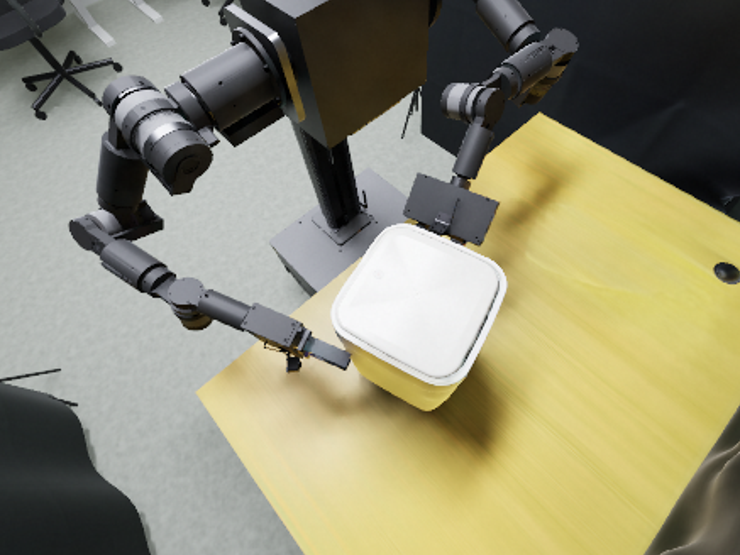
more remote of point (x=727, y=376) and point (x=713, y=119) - point (x=713, y=119)
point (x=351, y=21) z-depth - 610 millimetres
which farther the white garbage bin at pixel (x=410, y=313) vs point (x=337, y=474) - point (x=337, y=474)
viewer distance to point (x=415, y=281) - 557 millimetres
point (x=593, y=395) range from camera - 730 millimetres
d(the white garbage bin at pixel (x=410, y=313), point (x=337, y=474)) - 394 millimetres
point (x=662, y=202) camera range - 925 millimetres
